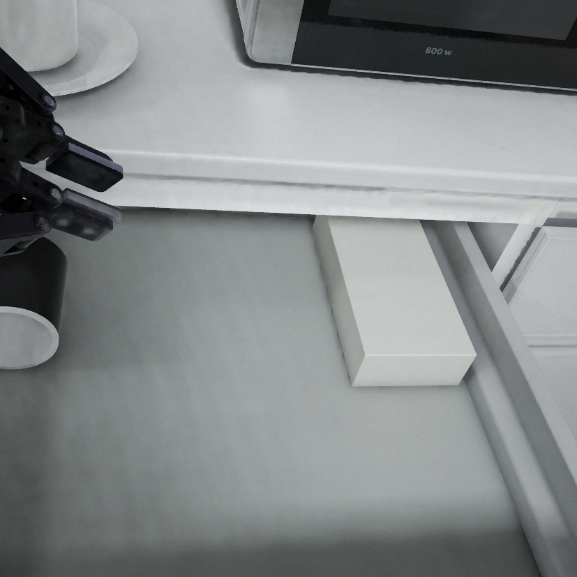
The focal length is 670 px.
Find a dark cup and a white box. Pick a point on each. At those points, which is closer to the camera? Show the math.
Dark cup: at (22, 304), depth ≈ 52.9 cm
White box: at (363, 266), depth ≈ 67.0 cm
Comparison: 52.9 < 67.0
Closer to the camera: dark cup
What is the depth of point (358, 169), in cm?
54.5
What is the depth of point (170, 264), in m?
0.694
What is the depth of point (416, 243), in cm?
71.1
